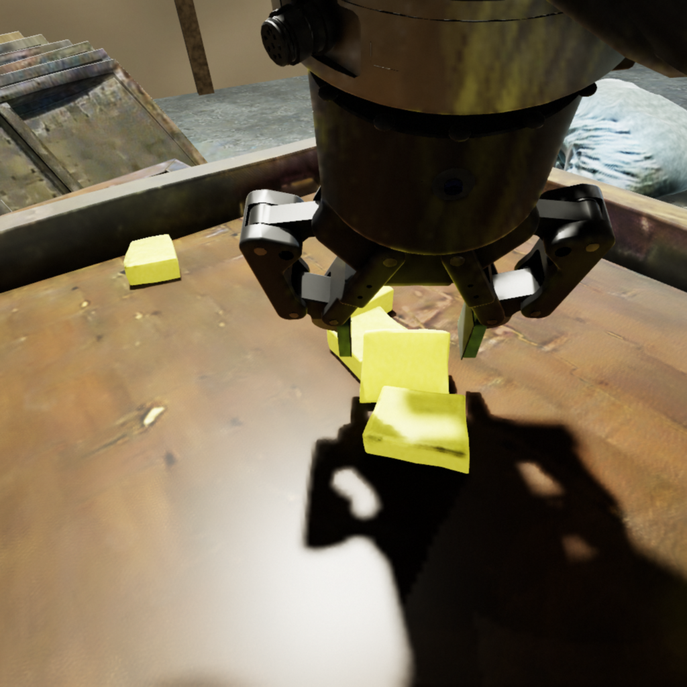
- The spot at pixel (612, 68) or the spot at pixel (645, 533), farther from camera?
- The spot at pixel (645, 533)
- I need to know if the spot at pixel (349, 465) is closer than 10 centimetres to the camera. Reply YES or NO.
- NO
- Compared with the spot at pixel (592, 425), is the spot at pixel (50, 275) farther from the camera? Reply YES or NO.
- YES
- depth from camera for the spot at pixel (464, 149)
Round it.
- 11 centimetres
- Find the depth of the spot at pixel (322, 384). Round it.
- 31 centimetres
